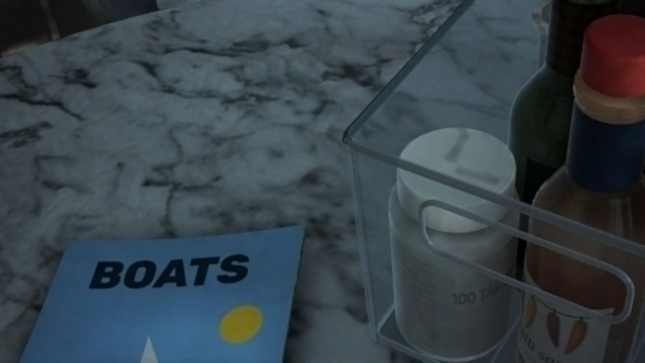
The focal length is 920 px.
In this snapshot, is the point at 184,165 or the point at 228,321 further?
the point at 184,165

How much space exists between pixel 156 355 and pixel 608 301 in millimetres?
204

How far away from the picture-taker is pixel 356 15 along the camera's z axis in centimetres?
62.7

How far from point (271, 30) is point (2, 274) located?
9.66 inches

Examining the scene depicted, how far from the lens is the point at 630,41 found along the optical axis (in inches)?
10.96

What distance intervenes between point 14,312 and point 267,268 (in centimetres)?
13.3

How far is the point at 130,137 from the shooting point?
556 mm

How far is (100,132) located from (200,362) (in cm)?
20.2

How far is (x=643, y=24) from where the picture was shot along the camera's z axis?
284mm

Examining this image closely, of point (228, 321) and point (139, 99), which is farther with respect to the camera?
point (139, 99)

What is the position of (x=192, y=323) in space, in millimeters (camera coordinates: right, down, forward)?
(-61, 67, 432)

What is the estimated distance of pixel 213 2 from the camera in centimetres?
65.6

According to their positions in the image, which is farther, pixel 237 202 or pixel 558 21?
pixel 237 202

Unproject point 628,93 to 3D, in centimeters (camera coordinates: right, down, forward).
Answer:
(9.4, -2.7, 28.2)

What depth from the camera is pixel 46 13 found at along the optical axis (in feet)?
5.662

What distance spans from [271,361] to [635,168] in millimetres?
180

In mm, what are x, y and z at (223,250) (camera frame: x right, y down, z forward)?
(-50, 35, 461)

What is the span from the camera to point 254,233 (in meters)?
0.463

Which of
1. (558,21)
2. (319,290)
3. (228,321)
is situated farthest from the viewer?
(319,290)

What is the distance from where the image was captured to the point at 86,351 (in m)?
0.433

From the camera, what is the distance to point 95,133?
22.14 inches

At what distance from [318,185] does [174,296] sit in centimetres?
10.9

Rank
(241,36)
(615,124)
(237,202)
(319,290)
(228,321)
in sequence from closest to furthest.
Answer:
(615,124) < (228,321) < (319,290) < (237,202) < (241,36)
